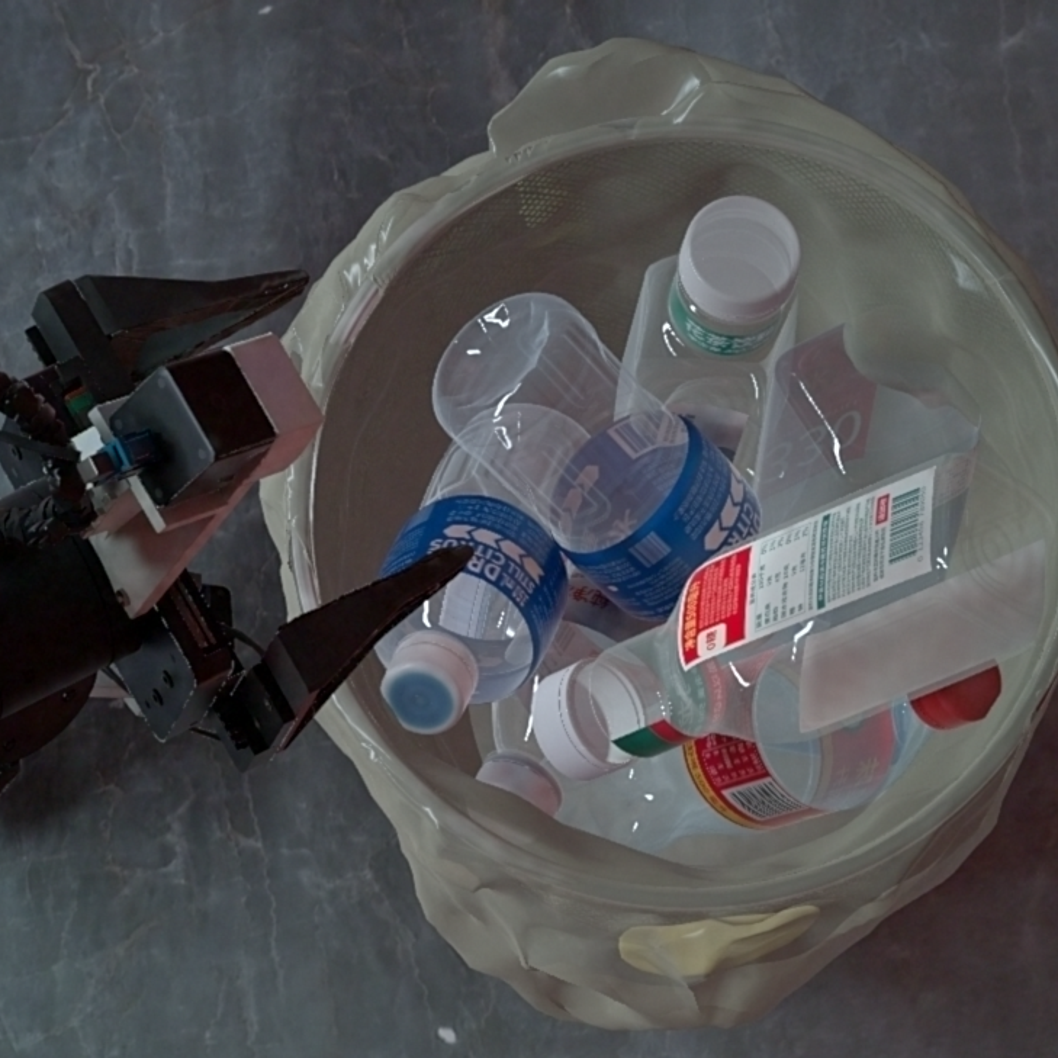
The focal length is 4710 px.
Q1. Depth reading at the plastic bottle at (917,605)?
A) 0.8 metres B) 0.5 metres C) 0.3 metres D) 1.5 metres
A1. D) 1.5 metres

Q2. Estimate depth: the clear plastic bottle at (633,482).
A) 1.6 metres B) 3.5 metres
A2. A) 1.6 metres

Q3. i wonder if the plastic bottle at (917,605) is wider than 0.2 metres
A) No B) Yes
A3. A) No

